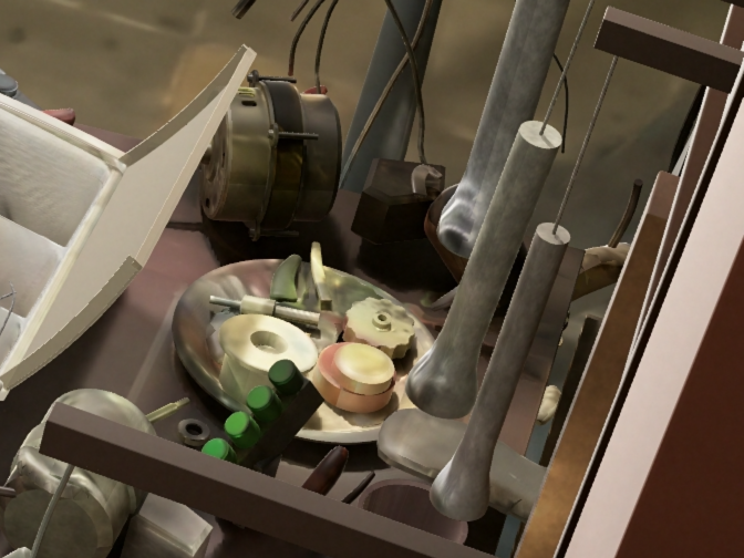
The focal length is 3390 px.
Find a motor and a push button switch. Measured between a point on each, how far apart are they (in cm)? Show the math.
Motor: pixel (254, 154), depth ≈ 214.6 cm
Push button switch: pixel (275, 432), depth ≈ 195.4 cm
Gap in the image plane ≈ 17.0 cm
Depth gap = 214.6 − 195.4 = 19.2 cm
Straight-line distance = √(gap in the image plane² + depth gap²) = √(17.0² + 19.2²) = 25.6 cm
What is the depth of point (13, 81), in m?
2.220
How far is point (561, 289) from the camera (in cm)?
223.5
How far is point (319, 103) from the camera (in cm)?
217.5
